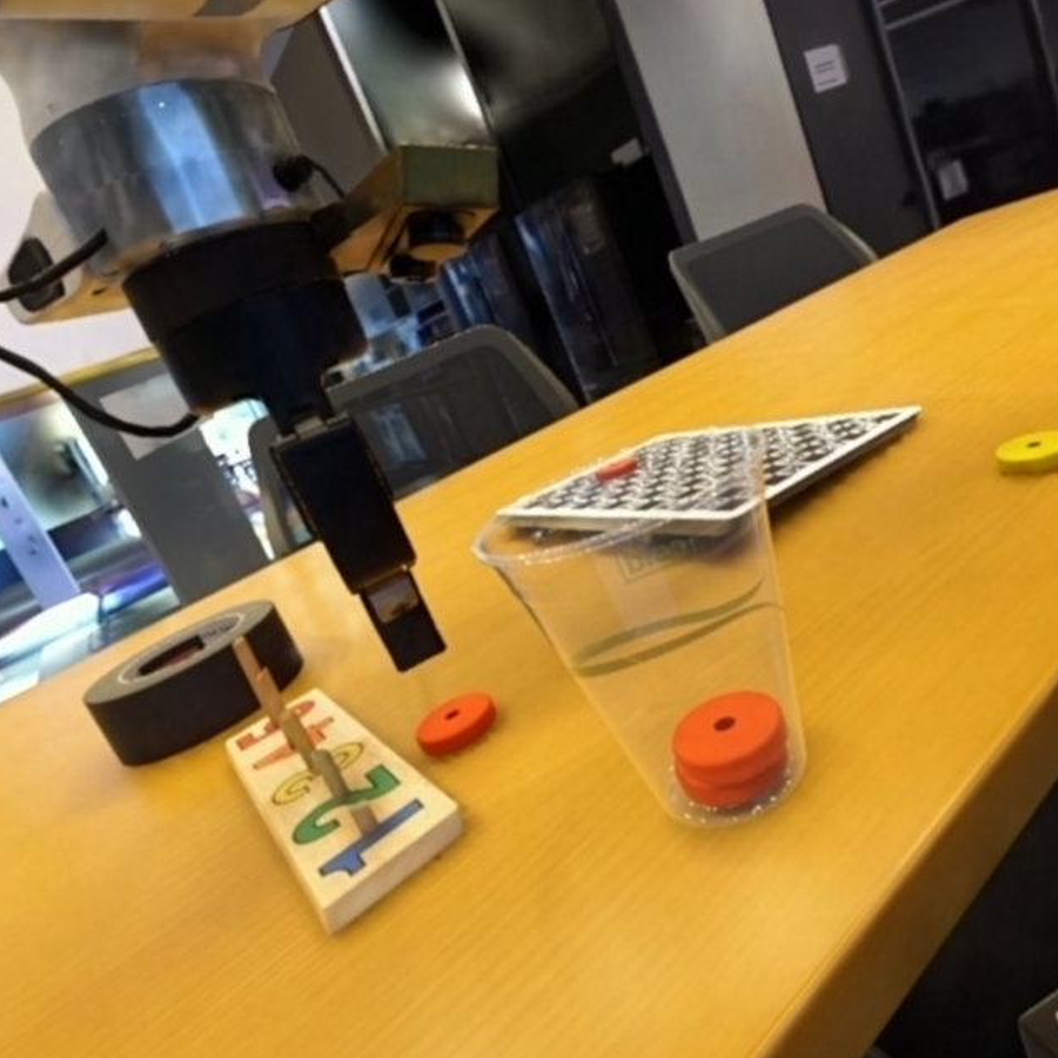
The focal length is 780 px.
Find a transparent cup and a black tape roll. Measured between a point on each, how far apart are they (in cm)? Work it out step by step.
Transparent cup: pixel (619, 574), depth ≈ 20.3 cm
Black tape roll: pixel (150, 686), depth ≈ 46.3 cm
Difference across the image ≈ 29.8 cm
Depth difference = 46.3 - 20.3 = 26.0 cm
Distance = √(difference across the image² + depth difference²) = √(29.8² + 26.0²) = 39.5 cm
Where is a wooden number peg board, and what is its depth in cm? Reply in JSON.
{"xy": [354, 829], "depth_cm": 30.0}
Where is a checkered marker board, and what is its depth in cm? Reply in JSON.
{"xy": [817, 456], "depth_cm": 50.9}
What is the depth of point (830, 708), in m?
0.280
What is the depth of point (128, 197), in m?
0.263
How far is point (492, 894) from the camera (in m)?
0.254
